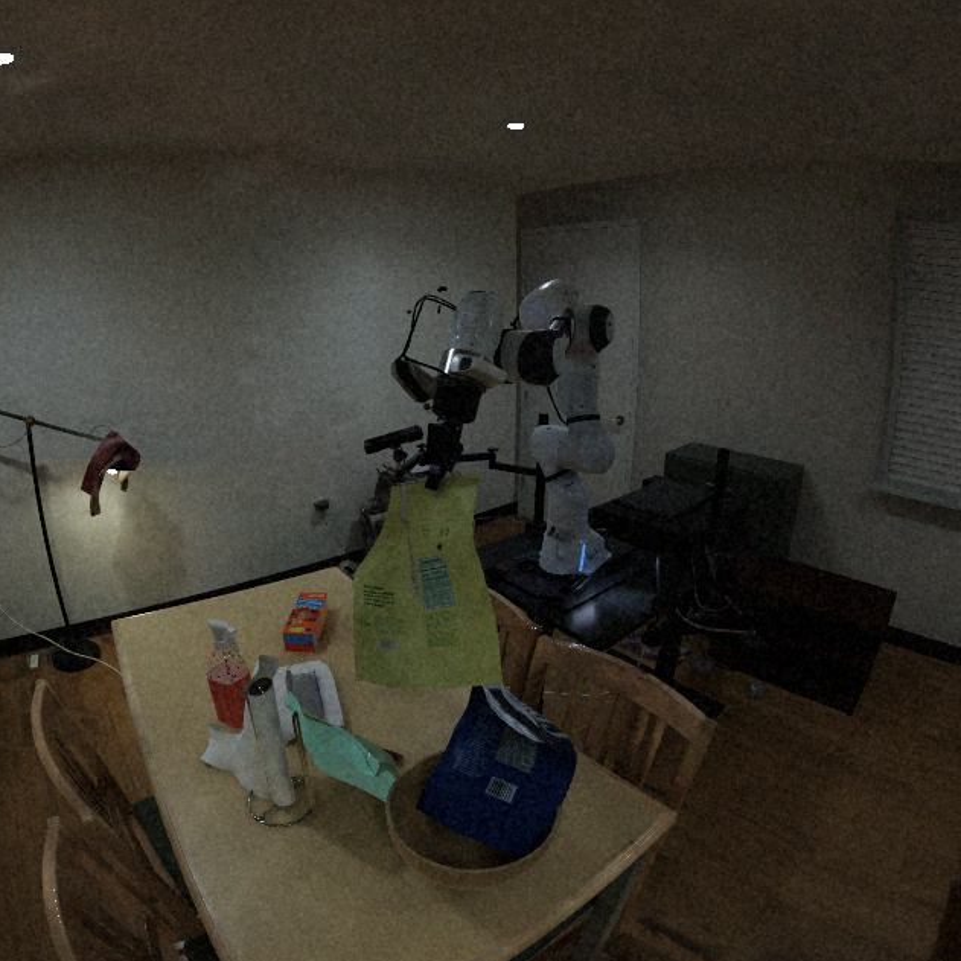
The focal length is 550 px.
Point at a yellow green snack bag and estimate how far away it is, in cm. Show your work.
Position in the image: (437, 616)
Edges: (410, 484), (430, 689)
Size in the image = √((430 - 410)² + (689 - 484)²) = 206 px
True size ≈ 32.9 cm
Distance from the camera = focal length × true size / size in the image = 550 × 32.9 / 206 = 87.8 cm
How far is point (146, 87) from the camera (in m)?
1.499
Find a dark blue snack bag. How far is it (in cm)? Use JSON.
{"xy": [500, 788], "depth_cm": 71.9}
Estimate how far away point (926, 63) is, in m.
0.884
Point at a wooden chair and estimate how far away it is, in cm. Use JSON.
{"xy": [63, 916], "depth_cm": 42.3}
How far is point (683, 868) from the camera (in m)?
1.205
